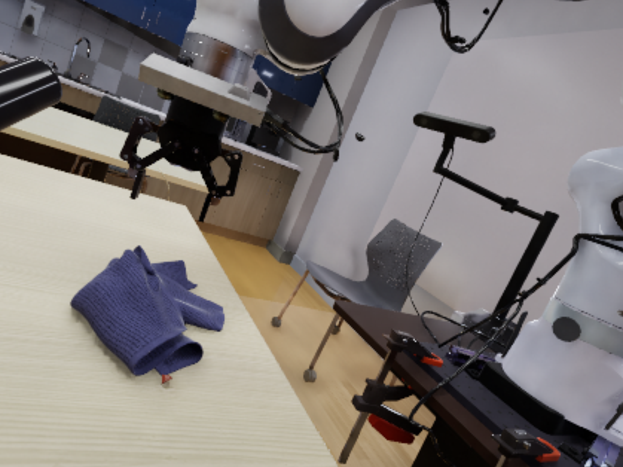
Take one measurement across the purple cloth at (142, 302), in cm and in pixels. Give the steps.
Physical size ≈ 16.8 cm
Edge pixels: (109, 261), (194, 364)
Size in pixels = √((194 − 109)² + (364 − 261)²) = 134 px
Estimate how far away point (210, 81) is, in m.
0.42
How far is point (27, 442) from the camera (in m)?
0.31
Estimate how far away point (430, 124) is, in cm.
90.1
